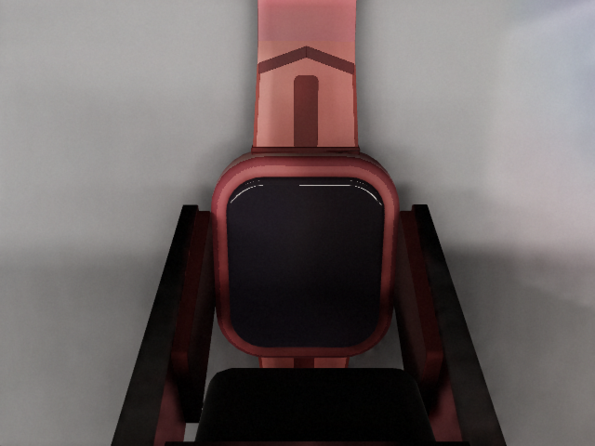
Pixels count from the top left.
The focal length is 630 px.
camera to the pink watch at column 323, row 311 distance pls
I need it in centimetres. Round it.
about 15 cm
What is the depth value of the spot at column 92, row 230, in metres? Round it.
about 0.16 m
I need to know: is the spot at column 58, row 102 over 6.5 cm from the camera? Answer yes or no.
yes
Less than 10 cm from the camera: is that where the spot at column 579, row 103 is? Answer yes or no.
no
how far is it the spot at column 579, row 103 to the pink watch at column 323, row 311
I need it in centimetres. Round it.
about 8 cm
